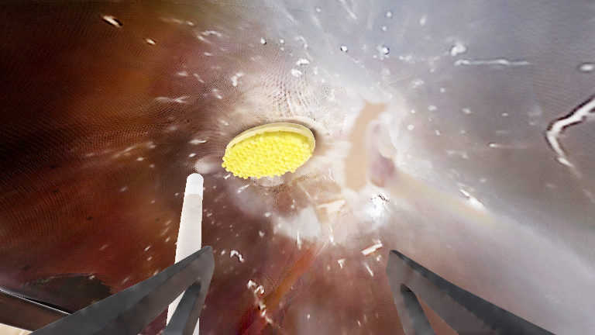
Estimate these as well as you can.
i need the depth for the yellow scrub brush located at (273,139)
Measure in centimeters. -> 25.2 centimeters
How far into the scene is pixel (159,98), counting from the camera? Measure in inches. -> 8.8 inches
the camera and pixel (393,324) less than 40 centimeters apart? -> yes
